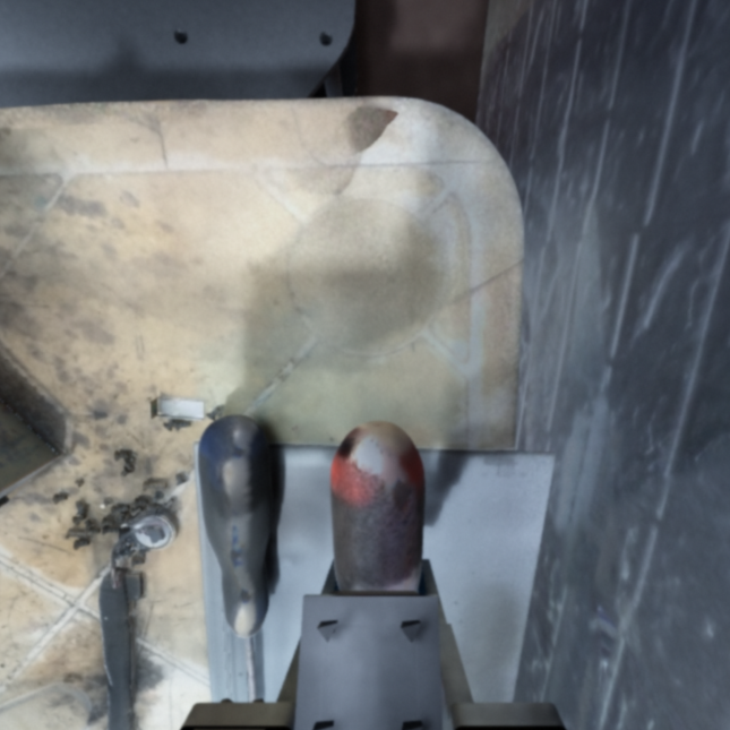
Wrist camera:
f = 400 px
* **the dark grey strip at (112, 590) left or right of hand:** Left
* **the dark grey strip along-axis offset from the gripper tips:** 2.2 centimeters
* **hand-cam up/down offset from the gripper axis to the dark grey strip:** Down: 2.0 centimeters
